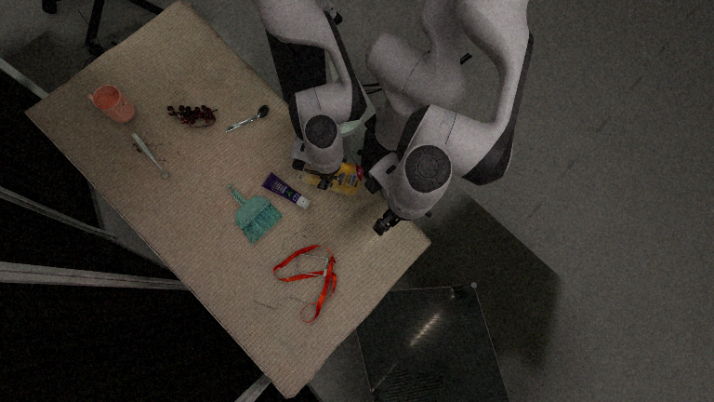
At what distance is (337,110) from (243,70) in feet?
1.876

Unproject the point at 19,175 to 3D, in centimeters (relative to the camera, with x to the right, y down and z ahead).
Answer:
(-112.2, -8.5, 139.1)

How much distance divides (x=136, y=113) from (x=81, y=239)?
17.55 inches

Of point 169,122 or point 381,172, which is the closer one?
point 381,172

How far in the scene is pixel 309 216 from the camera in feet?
4.126

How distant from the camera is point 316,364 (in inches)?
45.61

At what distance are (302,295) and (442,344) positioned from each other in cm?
56.9

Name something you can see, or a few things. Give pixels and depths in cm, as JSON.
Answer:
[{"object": "pink container", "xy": [119, 102], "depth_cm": 122.3}, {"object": "toothpaste tube", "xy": [294, 195], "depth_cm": 123.4}, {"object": "teal hand broom", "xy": [255, 215], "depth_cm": 124.5}, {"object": "orange lanyard", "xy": [308, 264], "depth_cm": 121.7}]

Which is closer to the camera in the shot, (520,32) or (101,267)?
(520,32)

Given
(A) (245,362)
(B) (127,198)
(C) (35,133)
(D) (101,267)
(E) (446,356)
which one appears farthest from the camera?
(C) (35,133)

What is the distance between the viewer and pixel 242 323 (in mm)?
1177

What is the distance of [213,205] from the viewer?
1255 mm

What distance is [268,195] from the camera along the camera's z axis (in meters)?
1.268

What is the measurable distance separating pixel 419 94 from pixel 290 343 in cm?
75.1

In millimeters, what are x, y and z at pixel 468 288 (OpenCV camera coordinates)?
(400, 316, 1509)

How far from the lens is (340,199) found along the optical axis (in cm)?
127.5

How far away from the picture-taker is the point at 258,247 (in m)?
1.229

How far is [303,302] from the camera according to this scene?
119.7cm
